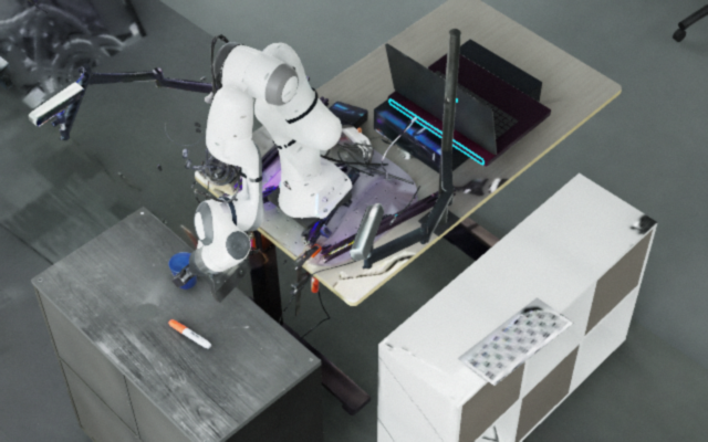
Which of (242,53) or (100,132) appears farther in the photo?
(100,132)

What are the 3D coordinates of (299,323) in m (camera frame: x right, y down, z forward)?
(-0.189, 0.353, 4.172)

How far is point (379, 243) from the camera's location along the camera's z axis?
11.302ft

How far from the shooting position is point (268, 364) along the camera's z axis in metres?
3.146

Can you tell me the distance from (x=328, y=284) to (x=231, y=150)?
0.605 metres

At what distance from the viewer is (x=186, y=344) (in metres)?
3.188

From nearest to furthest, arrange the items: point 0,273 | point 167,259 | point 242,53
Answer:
point 242,53
point 167,259
point 0,273

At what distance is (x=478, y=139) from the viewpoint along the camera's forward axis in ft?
11.488

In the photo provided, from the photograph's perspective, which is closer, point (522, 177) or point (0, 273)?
point (0, 273)

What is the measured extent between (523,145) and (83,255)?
4.439ft

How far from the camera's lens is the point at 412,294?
13.945ft

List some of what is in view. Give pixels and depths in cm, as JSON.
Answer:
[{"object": "checkered pattern board", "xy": [489, 353], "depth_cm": 333.5}]

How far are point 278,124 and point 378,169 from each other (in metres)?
0.500

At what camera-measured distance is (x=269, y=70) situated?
113.02 inches

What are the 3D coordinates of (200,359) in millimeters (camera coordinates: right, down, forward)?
(-400, 363, 3156)

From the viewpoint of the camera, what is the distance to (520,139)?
3706 mm

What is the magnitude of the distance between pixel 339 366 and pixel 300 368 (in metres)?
0.926

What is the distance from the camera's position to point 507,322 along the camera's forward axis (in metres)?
3.404
